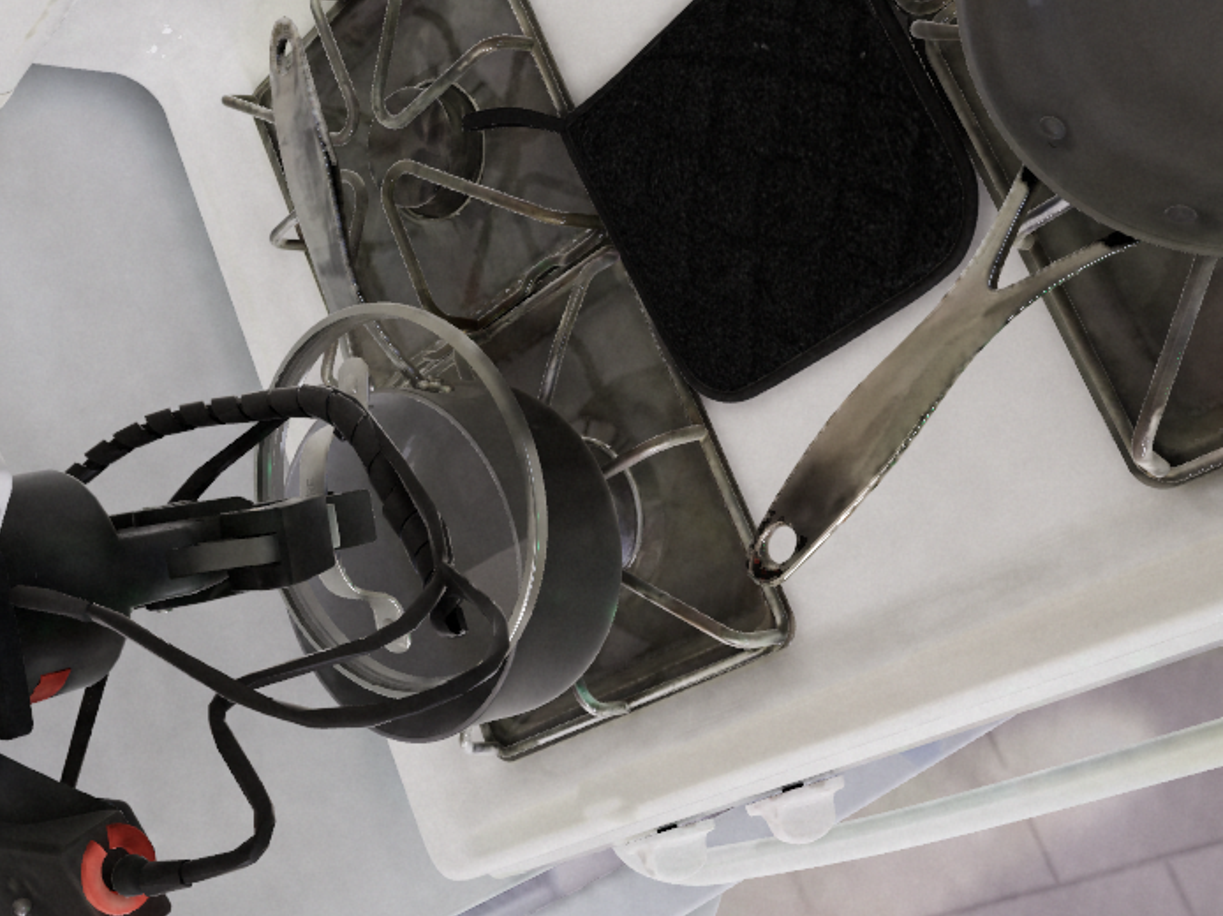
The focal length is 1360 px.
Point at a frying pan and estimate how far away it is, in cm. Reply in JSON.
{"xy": [1144, 80], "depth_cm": 48.0}
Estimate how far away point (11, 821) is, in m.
0.398
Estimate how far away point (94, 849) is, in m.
0.375
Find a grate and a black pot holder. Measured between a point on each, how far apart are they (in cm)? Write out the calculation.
Grate: at (1160, 390), depth: about 48.7 cm
Black pot holder: at (730, 120), depth: about 63.0 cm
Gap in the image plane: about 18.5 cm
Depth gap = 63.0 - 48.7 = 14.3 cm
Distance = sqrt(gap in the image plane^2 + depth gap^2) = sqrt(18.5^2 + 14.3^2) = 23.4 cm
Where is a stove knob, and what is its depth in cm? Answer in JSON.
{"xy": [667, 856], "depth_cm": 75.9}
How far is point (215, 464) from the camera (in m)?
0.528
